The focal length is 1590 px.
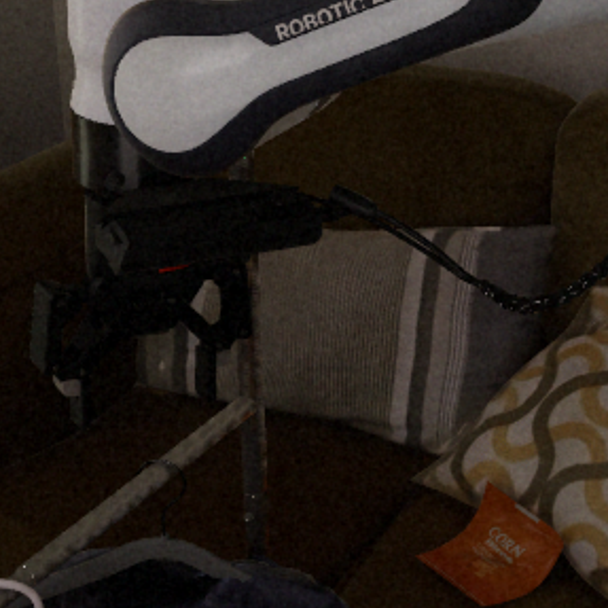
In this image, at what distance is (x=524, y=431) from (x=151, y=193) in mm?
1041

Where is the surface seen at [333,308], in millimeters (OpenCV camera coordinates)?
(41, 6, 2184)

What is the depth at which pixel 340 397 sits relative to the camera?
220.3 cm

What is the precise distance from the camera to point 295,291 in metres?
2.22

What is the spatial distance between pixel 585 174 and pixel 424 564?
0.61 metres

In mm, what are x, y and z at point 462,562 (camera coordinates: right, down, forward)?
(189, 309, 1879)

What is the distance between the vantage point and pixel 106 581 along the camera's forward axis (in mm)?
1485

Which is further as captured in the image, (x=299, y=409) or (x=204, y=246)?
(x=299, y=409)

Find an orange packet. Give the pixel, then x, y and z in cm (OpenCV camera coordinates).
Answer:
(517, 562), at (25.4, 30.7, 186.7)

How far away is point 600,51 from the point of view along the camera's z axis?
2.42 metres

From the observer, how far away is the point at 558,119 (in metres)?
2.29

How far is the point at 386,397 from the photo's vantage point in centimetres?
217.2

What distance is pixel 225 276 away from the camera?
1.08 m

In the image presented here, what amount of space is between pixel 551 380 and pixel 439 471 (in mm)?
191

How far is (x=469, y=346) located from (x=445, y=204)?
0.26 metres

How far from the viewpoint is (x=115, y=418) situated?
229.1cm
